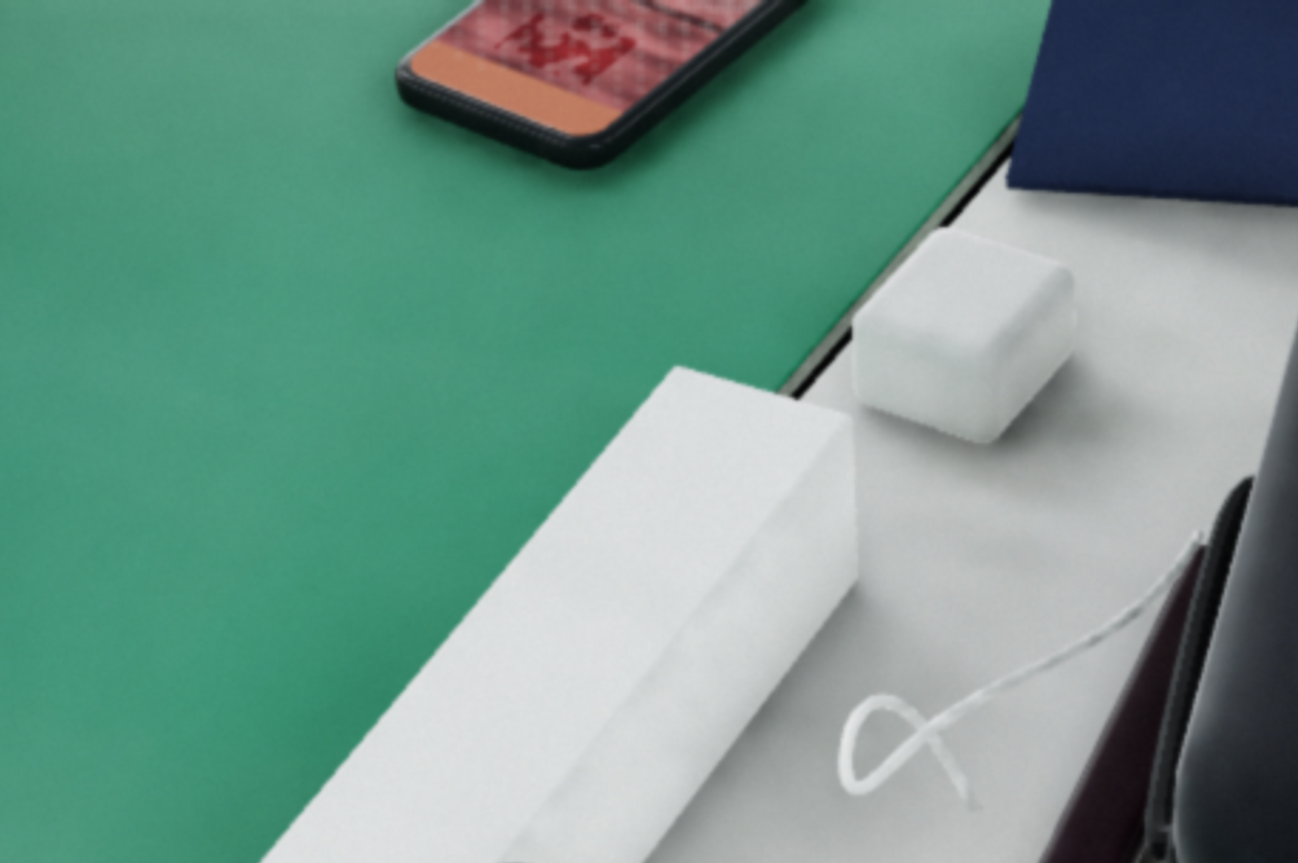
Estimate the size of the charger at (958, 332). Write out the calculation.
Physical size ≈ 5.1 cm
Endpoints: (866, 302), (1058, 365)
Size in the image = √((1058 - 866)² + (365 - 302)²) = 202 px
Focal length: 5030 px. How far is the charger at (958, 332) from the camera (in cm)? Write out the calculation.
Distance from the camera = focal length × physical size / size in the image = 5030 × 5.1 / 202 = 127.0 cm
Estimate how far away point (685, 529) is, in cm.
111.0
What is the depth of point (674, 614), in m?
1.088
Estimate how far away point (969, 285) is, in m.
1.209
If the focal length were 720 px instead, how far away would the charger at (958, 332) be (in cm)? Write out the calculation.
Distance from the camera = focal length × physical size / size in the image = 720 × 5.1 / 202 = 18.2 cm
